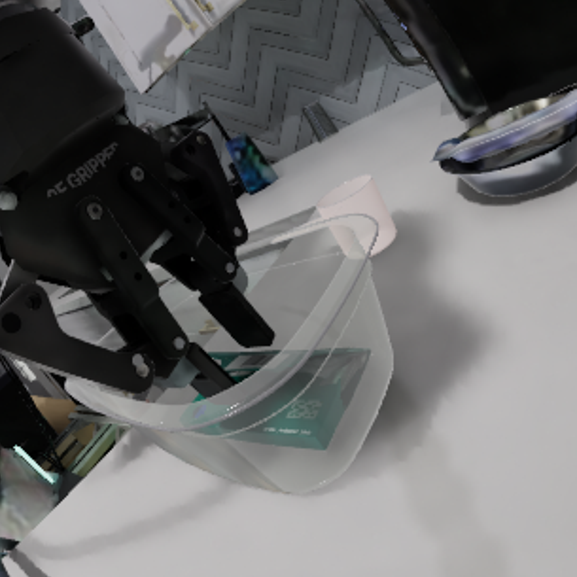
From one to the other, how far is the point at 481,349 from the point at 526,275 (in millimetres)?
48

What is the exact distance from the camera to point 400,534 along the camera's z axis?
0.099 meters

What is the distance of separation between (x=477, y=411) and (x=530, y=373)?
2.4cm

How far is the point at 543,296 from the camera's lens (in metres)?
0.144

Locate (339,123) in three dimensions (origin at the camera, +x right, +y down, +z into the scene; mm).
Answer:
(161, -468, 1020)

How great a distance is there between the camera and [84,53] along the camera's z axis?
97 mm

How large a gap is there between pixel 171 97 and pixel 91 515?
133.6 cm

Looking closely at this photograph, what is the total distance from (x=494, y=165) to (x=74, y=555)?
38.0 cm

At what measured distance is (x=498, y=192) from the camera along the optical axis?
0.716ft

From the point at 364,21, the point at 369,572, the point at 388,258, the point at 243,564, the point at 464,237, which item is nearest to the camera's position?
the point at 369,572

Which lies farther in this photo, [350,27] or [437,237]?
[350,27]

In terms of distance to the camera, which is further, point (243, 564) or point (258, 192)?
point (258, 192)

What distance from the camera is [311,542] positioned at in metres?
0.111

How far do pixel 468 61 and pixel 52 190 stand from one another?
392mm

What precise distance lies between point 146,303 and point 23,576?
17.8 centimetres

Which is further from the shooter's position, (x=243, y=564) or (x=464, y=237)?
(x=464, y=237)

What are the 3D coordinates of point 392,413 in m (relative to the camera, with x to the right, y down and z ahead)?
(0.043, 0.051, 0.146)

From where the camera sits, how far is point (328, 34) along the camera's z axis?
33.85 inches

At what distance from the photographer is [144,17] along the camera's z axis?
69.5cm

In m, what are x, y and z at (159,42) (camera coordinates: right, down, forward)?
(-0.292, -0.586, 0.729)

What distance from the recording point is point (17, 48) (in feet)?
0.250

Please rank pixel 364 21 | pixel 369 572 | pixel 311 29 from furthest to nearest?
1. pixel 311 29
2. pixel 364 21
3. pixel 369 572

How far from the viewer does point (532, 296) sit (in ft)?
0.488
